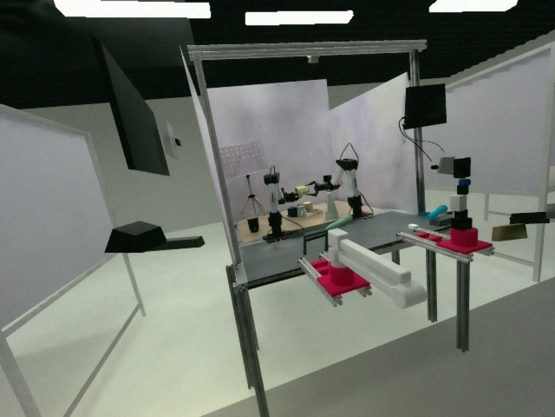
What is the depth value of the spot at (371, 181) in m? Leave out the unit.
Answer:
1.75
What is the depth value of the white tapered block located at (334, 215) in m? Leave out the unit.
Answer:
1.56
What is the depth value of the spot at (429, 231) in m? Leave out the unit.
Answer:
1.00
What is the depth value of the spot at (246, 122) in m? Leave out the unit.
Answer:
1.97
